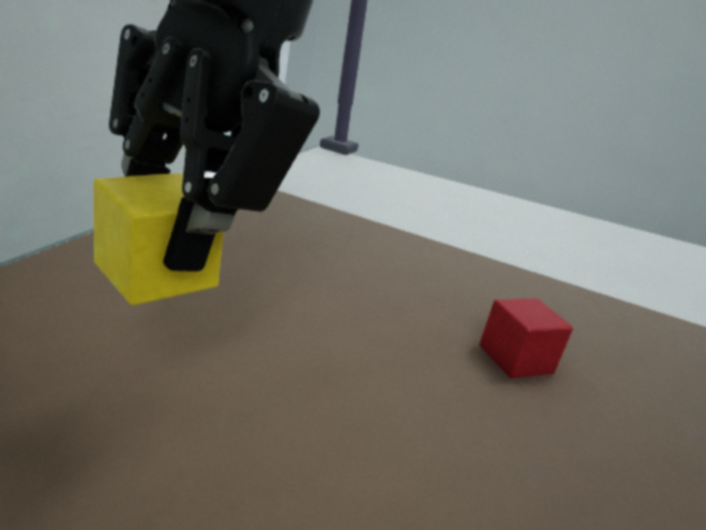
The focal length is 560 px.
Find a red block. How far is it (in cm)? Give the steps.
Pixel: (519, 338)
Edges: (486, 322), (562, 354)
Apparent span = √((562 − 486)² + (354 − 322)²) = 82 px
True span ≈ 6.8 cm
Depth = focal length × true span / apparent span = 560 × 6.8 / 82 = 46.4 cm
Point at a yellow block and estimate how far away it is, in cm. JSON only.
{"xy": [142, 224], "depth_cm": 26.0}
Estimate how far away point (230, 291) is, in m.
0.512
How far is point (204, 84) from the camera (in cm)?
25.3
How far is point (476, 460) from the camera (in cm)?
37.6
